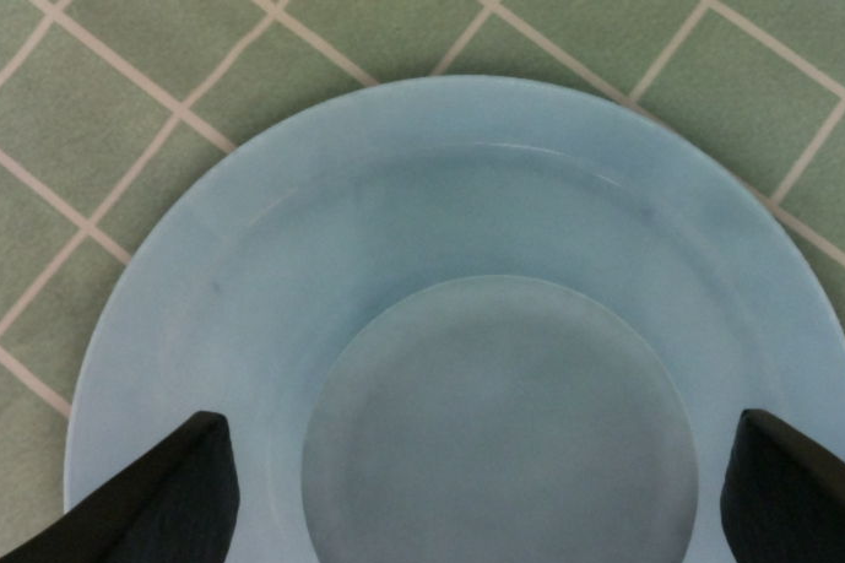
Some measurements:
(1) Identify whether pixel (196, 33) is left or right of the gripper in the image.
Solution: left
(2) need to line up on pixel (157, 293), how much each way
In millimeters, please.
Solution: left by 76, up by 6
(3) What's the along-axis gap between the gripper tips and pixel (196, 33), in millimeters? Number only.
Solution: 104
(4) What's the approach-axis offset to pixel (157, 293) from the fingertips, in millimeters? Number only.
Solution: 54
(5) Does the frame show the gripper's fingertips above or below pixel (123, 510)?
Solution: above
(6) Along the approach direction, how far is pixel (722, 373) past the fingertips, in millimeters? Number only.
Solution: 51
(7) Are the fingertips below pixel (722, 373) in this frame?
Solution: yes
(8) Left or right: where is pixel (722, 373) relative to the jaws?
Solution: right
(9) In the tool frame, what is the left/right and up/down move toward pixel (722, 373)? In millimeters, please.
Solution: right by 64, down by 15
